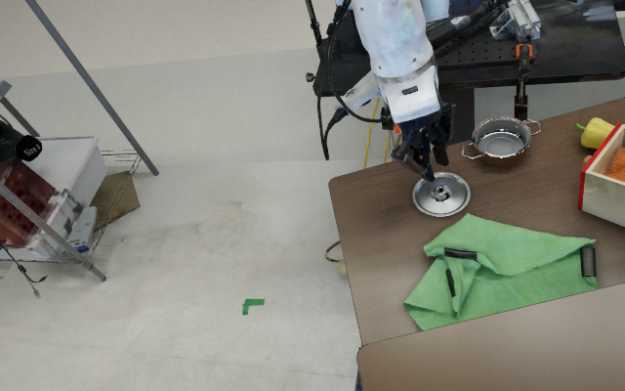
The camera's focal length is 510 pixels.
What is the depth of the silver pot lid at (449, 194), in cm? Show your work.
Physical size ≈ 9.9 cm
Endpoints: (412, 194), (470, 194)
Size in pixels = 470 − 412 = 58 px
Distance = focal length × physical size / size in pixels = 510 × 9.9 / 58 = 87.1 cm
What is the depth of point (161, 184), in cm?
216.9
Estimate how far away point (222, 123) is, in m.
2.32
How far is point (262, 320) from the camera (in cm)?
164.4
